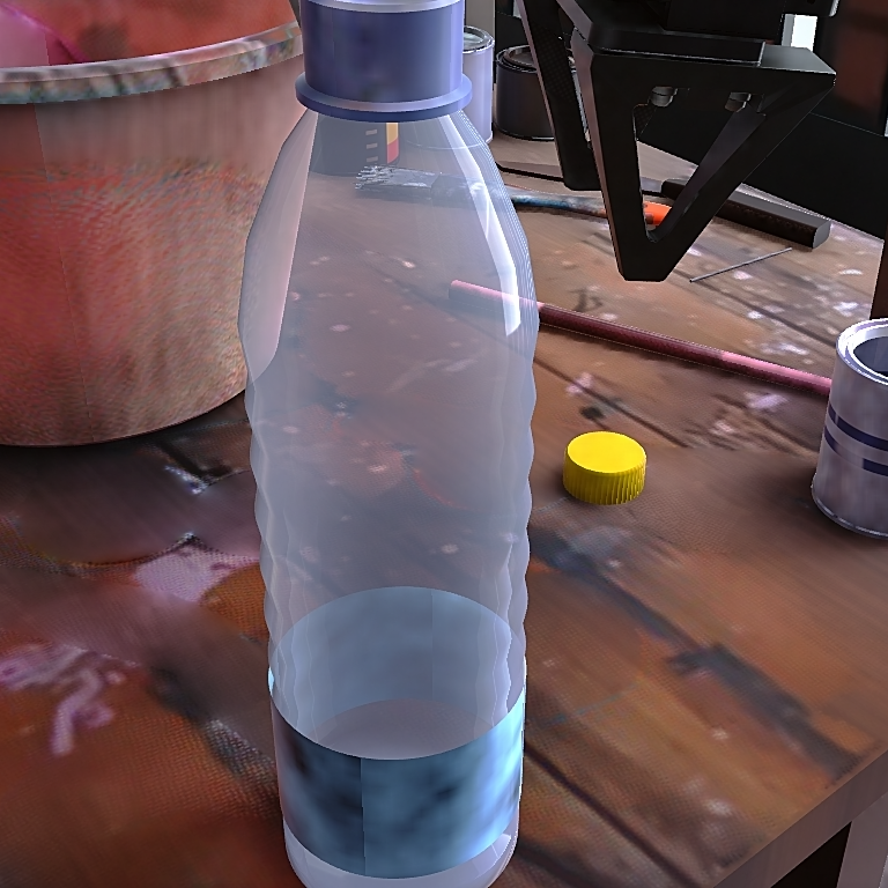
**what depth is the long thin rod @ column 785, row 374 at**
0.580m

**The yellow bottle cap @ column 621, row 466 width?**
0.031m

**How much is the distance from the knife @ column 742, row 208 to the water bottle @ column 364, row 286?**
0.511m

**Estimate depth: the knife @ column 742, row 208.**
0.728m

